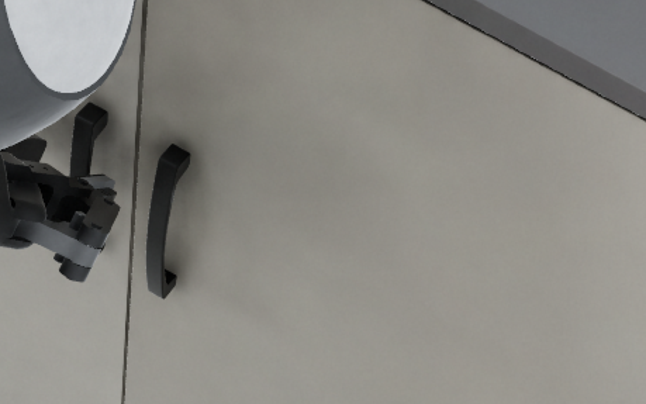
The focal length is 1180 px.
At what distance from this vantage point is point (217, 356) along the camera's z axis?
2.306 feet

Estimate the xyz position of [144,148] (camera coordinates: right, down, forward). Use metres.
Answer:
(-0.088, -0.026, 0.593)

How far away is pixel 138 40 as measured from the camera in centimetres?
53.7

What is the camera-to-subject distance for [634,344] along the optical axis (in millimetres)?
504

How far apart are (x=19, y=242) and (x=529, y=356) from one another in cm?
23.6

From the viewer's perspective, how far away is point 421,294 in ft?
1.832

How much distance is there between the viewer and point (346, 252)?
56.6 centimetres

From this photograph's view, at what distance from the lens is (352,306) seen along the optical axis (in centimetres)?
59.4

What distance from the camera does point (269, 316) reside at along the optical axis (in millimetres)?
641

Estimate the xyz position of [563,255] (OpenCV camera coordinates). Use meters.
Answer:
(0.101, 0.022, 0.489)

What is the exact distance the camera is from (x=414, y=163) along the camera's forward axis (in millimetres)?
498

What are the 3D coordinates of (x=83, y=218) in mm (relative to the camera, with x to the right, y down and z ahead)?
(-103, 8, 519)

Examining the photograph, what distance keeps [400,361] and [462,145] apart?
0.553ft

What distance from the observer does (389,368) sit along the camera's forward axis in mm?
617
